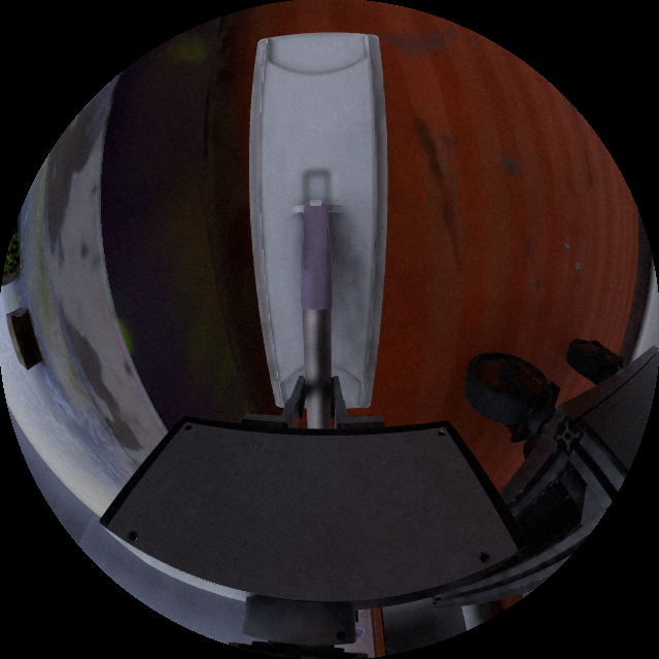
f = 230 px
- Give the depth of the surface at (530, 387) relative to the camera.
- It's roughly 21.2 cm from the lens.
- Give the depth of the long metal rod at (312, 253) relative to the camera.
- It's roughly 14.9 cm from the lens.
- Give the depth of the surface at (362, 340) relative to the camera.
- It's roughly 21.5 cm from the lens.
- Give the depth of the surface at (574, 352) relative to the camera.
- It's roughly 30.6 cm from the lens.
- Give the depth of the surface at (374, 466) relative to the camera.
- It's roughly 8.2 cm from the lens.
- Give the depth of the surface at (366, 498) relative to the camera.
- It's roughly 6.6 cm from the lens.
